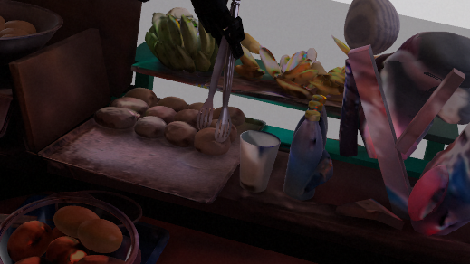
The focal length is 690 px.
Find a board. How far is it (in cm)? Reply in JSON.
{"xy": [71, 68], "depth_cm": 149.9}
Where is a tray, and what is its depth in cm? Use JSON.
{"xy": [88, 146], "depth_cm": 138.8}
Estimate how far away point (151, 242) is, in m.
1.301
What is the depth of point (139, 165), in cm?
134.7
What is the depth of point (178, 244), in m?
1.315
